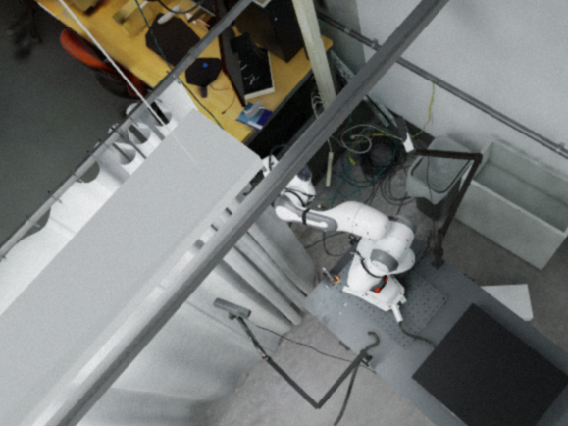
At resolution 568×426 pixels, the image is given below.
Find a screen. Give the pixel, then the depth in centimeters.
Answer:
(232,47), 321.3 centimeters

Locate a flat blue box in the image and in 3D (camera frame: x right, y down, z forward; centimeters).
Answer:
(249, 116), at (-20.6, -58.1, 348.4)

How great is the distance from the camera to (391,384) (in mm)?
2540

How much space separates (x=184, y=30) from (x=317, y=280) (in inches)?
73.88

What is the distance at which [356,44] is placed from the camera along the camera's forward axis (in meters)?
3.799

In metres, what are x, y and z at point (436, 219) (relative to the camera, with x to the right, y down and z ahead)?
(1.008, 0.043, 3.812)

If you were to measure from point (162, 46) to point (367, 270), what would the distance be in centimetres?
235.2

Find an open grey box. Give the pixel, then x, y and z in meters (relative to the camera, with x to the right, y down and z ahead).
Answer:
[506,191], at (1.314, -0.124, 3.389)

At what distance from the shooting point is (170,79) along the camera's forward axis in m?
1.623

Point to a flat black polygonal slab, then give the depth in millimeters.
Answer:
(201, 75), 3688 millimeters

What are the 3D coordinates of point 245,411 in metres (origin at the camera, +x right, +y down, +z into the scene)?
(-0.244, 1.268, 3.678)

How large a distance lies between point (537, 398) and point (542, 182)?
140.0 cm

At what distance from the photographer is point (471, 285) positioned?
2.615 metres

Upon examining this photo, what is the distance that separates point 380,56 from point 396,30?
80 millimetres

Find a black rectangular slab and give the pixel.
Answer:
[504, 399]

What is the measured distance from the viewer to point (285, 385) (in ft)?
12.079

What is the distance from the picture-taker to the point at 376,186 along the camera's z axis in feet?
13.202

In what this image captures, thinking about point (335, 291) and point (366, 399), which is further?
point (366, 399)

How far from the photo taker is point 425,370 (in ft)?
8.012

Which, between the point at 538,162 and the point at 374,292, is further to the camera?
the point at 538,162

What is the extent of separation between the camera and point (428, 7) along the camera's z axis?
140.6 centimetres

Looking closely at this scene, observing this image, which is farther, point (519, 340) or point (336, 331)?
point (336, 331)
